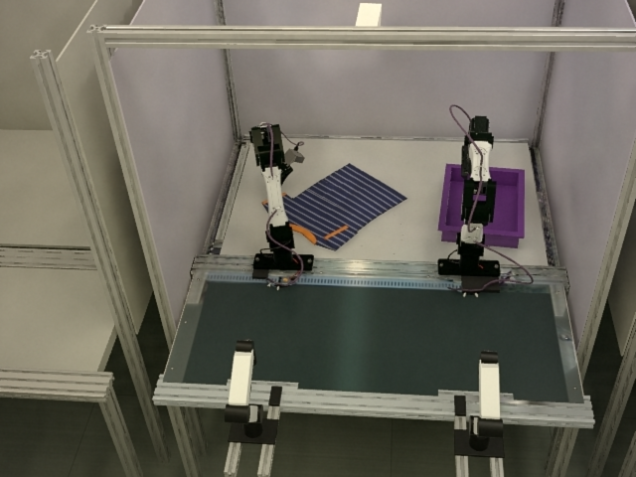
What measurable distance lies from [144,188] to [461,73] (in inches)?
55.18

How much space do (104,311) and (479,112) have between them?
160.5cm

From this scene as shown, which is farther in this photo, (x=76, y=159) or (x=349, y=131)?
(x=349, y=131)

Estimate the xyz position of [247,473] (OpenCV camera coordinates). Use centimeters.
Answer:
(-26.0, 87.2, 296.8)

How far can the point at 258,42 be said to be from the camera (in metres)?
1.85

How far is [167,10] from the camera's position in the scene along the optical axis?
2344 millimetres

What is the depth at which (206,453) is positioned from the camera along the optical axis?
3.02m

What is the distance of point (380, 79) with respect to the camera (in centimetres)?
307.6

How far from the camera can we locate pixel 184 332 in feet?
8.14

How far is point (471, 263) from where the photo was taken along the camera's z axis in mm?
2555

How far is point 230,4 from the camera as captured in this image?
2.92 metres

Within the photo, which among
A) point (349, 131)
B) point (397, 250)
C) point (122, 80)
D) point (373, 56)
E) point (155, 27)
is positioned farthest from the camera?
point (349, 131)

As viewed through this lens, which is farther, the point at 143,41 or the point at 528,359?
the point at 528,359

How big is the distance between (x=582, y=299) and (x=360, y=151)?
1.12 metres

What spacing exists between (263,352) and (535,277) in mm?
910

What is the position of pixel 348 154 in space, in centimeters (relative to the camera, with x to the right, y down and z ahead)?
(11.9, -32.9, 314.0)

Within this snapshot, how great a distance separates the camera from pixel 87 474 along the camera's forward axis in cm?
299.5
